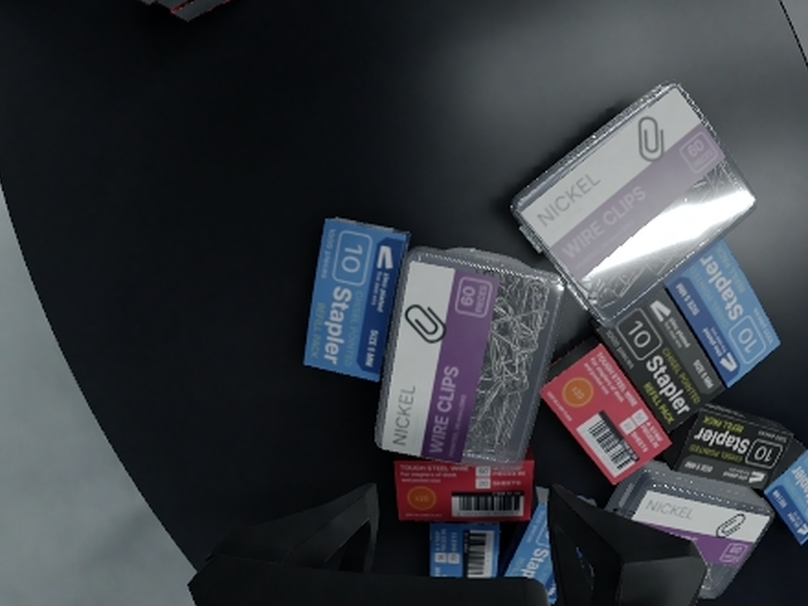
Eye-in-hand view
Query: fingertip offset to the blue staple box located at [737, 320] in gripper frame? Tell me briefly.
Result: 9.8 cm right, 6.2 cm up and 1.2 cm forward, gripper frame.
Query: Compute the x-y correction (end-effector frame, no approach) needed to point the gripper at the black staple box located at [711, 443]. Tell me briefly.
Result: 9.5 cm right and 1.3 cm up should do it.
Query: gripper pushed 1 cm where it points... still short of pixel [131, 267]? Answer yes or no.
Result: yes
Query: where's pixel [678, 289] from the tool tip, lateral vertical and depth
Tell me briefly.
Result: Roughly 7.3 cm right, 7.3 cm up and 1.2 cm forward.
Query: Find the left/right offset of pixel [259, 188] relative to the tips of the gripper. Tell me briefly.
Result: Should be 7.3 cm left.
Query: fingertips to the black staple box located at [711, 443], forward component along the gripper's axis only? Tell me briefly.
Result: 1.1 cm.
Query: Is the tool tip left of pixel [131, 267]? Answer yes or no.
Result: no
